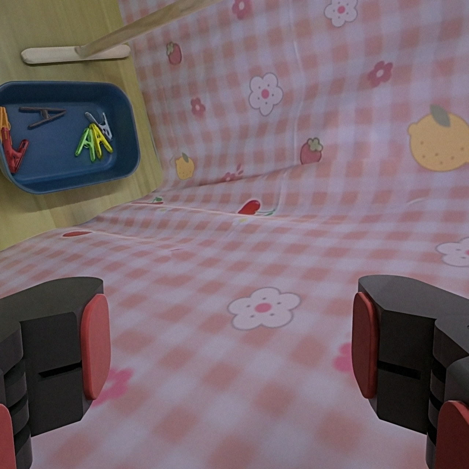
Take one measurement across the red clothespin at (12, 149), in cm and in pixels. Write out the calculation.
Real size ≈ 3.5 cm
Edge pixels: (4, 151), (27, 147)
Size in pixels = √((27 − 4)² + (151 − 147)²) = 23 px
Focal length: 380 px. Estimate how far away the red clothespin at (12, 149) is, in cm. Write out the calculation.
Distance = focal length × real size ÷ size in pixels = 380 × 3.5 ÷ 23 = 57.8 cm
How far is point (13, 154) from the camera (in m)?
0.603
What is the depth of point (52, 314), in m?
0.119
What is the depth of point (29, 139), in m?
0.639
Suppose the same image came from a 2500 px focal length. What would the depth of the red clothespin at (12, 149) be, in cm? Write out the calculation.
Distance = focal length × real size ÷ size in pixels = 2500 × 3.5 ÷ 23 = 380.4 cm
